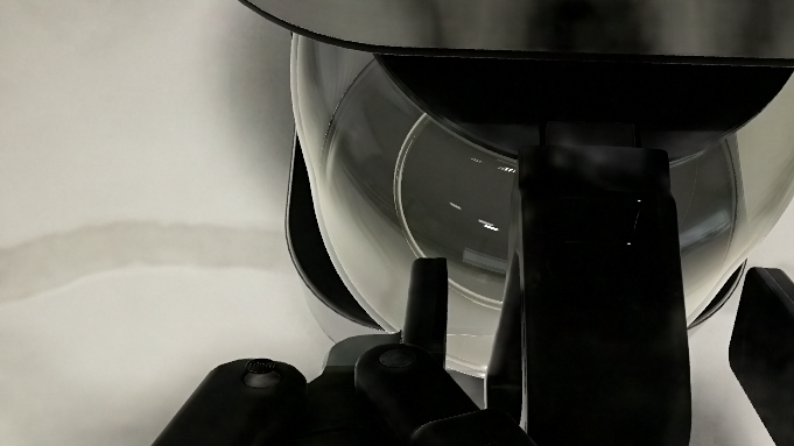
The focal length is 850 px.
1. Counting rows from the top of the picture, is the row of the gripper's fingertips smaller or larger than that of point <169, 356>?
smaller
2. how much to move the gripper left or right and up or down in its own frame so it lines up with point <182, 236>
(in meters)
left 0.122 m; down 0.039 m
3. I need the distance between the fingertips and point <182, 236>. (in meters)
0.181 m
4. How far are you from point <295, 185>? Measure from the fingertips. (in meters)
0.119 m
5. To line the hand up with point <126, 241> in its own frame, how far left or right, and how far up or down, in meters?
left 0.142 m; down 0.040 m
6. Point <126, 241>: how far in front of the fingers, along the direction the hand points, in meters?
0.126 m
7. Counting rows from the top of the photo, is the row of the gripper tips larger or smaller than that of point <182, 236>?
larger
